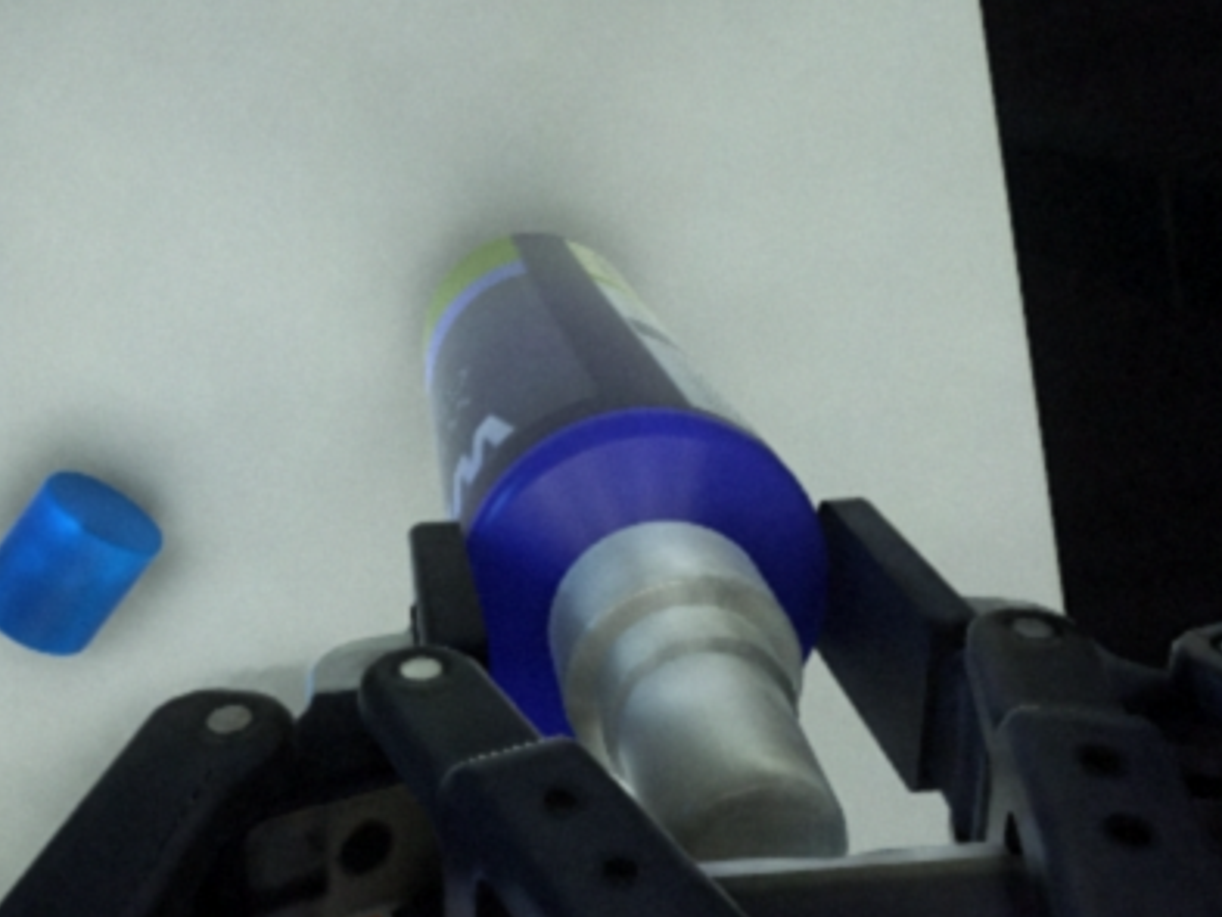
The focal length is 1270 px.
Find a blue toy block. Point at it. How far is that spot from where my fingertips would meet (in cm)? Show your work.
Where the fingertips would meet: pixel (635, 564), depth ~ 17.4 cm
Blue toy block: pixel (97, 564), depth ~ 28.7 cm
Forward = object depth - fingertip depth = 28.7 - 17.4 = 11.3 cm
Right of the fingertips ~ -10.8 cm
Down from the fingertips ~ 1.6 cm
Straight-line distance = sqrt(forward**2 + right**2 + down**2) = sqrt(11.3**2 + (-10.8)**2 + 1.6**2) = 15.7 cm
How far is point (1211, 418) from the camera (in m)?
1.167
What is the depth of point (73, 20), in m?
0.281
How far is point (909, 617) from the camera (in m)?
0.140
